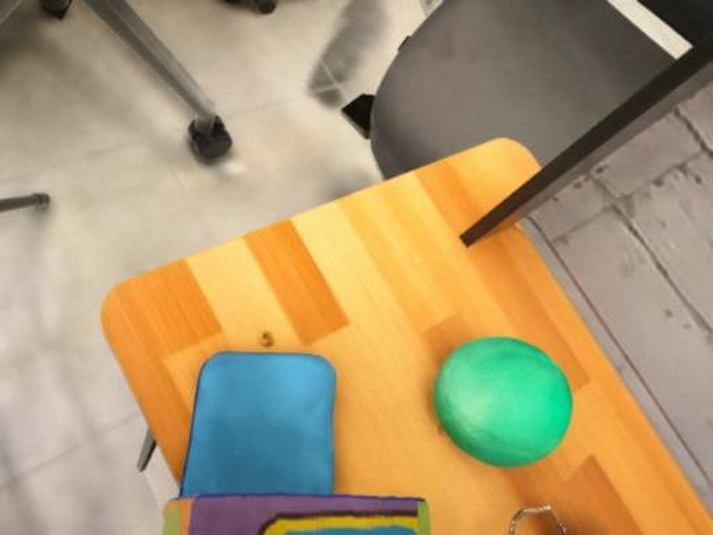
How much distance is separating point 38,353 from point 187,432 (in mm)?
620

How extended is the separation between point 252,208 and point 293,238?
2.225ft

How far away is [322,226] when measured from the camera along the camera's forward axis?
0.993 feet

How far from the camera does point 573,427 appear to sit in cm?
31.2

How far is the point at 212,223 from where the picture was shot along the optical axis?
910mm

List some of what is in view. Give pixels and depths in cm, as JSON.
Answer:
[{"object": "chair", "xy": [185, 87], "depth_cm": 84.3}, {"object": "green ball", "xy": [524, 400], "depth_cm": 23.4}]

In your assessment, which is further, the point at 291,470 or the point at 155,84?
the point at 155,84

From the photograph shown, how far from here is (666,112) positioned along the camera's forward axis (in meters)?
0.262

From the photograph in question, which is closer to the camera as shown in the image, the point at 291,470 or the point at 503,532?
the point at 291,470

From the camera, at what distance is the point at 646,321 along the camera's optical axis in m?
0.311

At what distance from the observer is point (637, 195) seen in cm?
28.9

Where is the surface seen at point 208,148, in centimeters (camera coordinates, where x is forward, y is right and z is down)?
(91.3, -24.6, -19.7)

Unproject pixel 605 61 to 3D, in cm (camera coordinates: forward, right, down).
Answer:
(65.5, 29.6, -24.4)

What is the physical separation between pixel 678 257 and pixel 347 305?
17.3 cm

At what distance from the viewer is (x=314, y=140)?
105.7cm

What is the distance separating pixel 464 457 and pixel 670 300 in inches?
5.49

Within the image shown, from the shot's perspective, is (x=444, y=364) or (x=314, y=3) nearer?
(x=444, y=364)

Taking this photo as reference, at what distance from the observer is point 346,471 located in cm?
25.5
